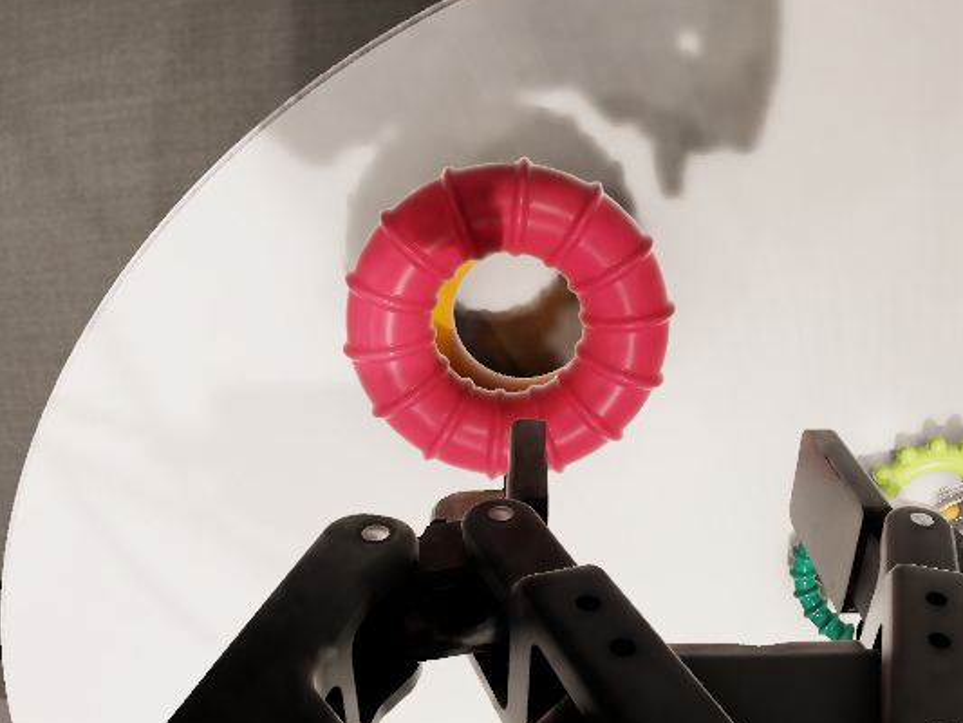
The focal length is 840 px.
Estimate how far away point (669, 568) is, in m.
0.319
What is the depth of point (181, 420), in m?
0.296
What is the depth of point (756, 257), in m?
0.266
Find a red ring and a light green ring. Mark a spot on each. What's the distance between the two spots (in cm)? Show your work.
Red ring: pixel (622, 315), depth ≈ 22.5 cm
Light green ring: pixel (962, 460), depth ≈ 27.8 cm
Offset across the image ≈ 14.2 cm
Depth offset = 27.8 - 22.5 = 5.3 cm
Total distance = sqrt(offset across the image^2 + depth offset^2) = sqrt(14.2^2 + 5.3^2) = 15.2 cm
